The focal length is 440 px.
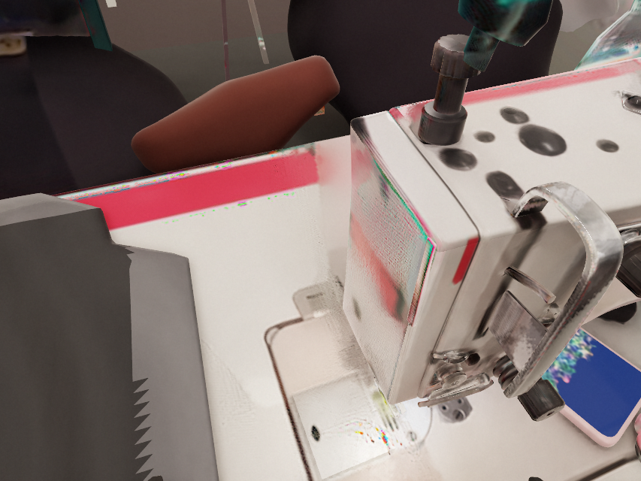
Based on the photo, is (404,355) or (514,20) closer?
(514,20)

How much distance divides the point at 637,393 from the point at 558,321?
0.874 ft

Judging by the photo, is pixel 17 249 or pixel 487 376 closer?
pixel 487 376

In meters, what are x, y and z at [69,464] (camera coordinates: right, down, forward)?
(-0.161, 0.144, 0.289)

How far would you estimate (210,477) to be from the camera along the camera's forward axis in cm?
28.6

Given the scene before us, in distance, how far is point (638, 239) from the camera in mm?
145

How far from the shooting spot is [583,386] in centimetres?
32.4

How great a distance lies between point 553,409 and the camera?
19.3 cm

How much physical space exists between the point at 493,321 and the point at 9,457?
12.38 inches

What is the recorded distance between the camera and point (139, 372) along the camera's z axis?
0.33m

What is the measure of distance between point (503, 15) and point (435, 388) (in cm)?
16.7

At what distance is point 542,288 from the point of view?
141 millimetres

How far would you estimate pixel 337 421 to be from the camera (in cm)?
31.4

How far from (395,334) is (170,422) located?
20.2cm

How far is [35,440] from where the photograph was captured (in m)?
0.30

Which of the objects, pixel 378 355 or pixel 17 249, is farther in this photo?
pixel 17 249

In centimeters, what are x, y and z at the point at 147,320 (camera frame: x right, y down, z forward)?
(-14.1, 6.6, 36.6)

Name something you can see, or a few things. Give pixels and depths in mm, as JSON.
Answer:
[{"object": "sewing machine slide plate", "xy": [351, 410], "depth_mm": 320}, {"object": "white sewing machine", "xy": [440, 286], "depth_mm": 151}]
